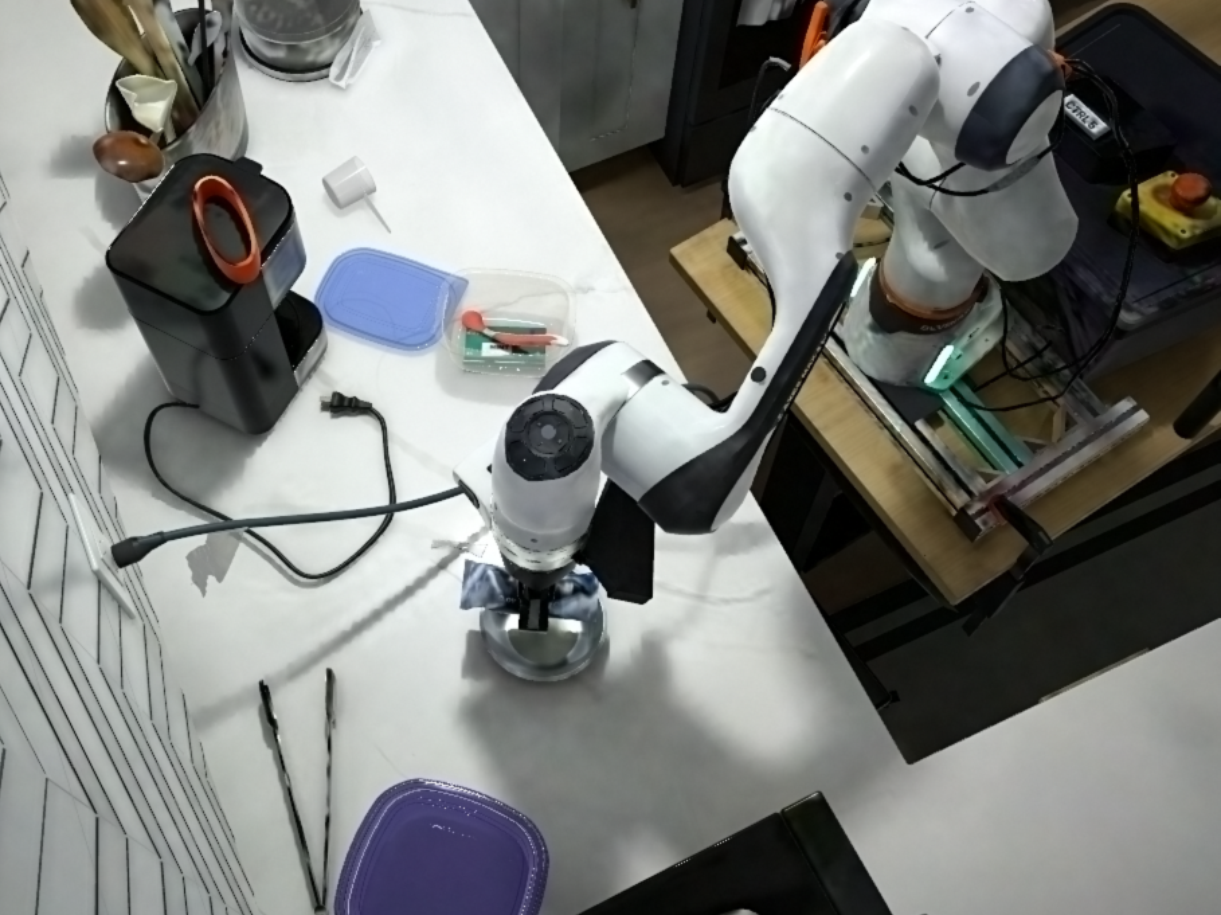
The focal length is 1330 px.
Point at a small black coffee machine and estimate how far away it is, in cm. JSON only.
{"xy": [242, 332], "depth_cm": 130.9}
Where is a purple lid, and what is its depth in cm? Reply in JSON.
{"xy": [419, 868], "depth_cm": 121.8}
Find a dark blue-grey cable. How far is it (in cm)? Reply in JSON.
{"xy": [122, 556], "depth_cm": 116.1}
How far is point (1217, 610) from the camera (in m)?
2.361
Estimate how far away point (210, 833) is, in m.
1.153
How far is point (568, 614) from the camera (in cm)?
130.5
